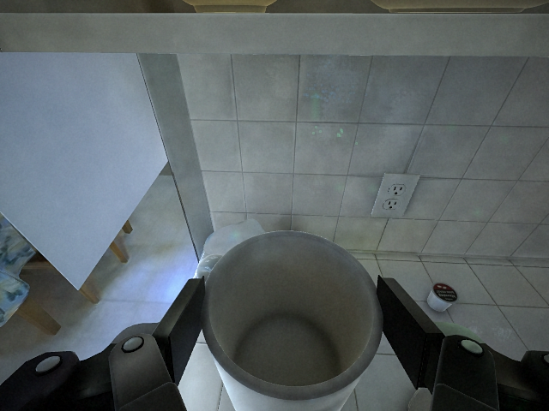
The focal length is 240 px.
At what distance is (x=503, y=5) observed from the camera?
0.179 metres

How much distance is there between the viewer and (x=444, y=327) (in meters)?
0.083

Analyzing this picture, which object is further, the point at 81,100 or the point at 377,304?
the point at 81,100

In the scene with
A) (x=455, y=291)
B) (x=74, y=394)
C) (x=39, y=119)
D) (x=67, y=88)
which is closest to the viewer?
(x=74, y=394)

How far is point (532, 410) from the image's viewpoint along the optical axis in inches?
2.40

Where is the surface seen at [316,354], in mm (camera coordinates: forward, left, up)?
(179, -31, -110)

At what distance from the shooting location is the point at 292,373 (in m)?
0.170

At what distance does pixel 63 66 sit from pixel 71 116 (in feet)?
0.191

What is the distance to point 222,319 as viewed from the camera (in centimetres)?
14.2

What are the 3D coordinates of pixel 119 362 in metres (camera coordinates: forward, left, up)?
(0.064, 0.041, -0.041)

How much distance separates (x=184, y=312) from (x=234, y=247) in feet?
0.171

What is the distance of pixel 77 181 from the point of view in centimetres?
32.6

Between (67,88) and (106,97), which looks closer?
(67,88)

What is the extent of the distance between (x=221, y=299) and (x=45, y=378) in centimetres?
8.2

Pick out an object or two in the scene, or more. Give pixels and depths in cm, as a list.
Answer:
- white cup (307, 307): 18.9 cm

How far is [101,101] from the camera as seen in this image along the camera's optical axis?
1.212ft

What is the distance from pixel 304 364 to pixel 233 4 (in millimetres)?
313

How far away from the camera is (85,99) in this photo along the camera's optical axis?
0.338 metres
